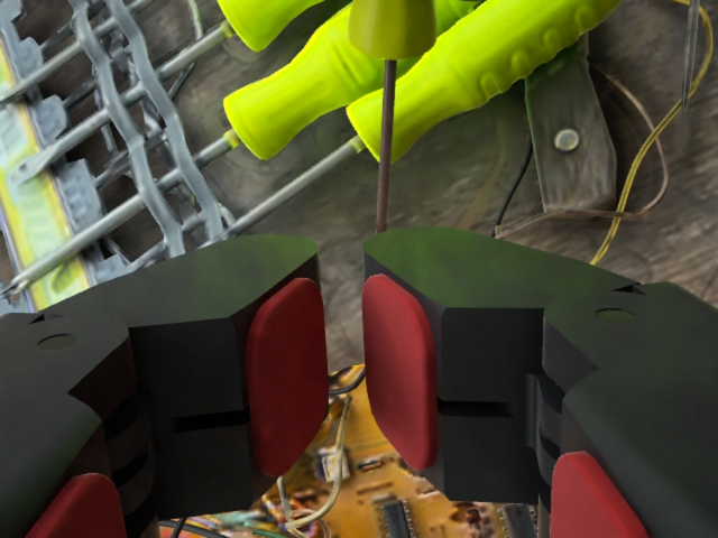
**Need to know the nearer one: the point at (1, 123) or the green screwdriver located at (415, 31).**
The green screwdriver located at (415, 31) is the nearer one.

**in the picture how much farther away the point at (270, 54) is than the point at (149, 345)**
Estimated 161 millimetres.

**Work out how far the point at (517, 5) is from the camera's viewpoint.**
The point at (517, 5) sits about 227 millimetres away.

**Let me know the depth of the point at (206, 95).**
Around 302 millimetres.

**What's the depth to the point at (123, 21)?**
The camera is 299 millimetres from the point at (123, 21).

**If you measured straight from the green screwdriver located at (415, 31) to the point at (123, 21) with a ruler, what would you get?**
Straight line: 162 millimetres.

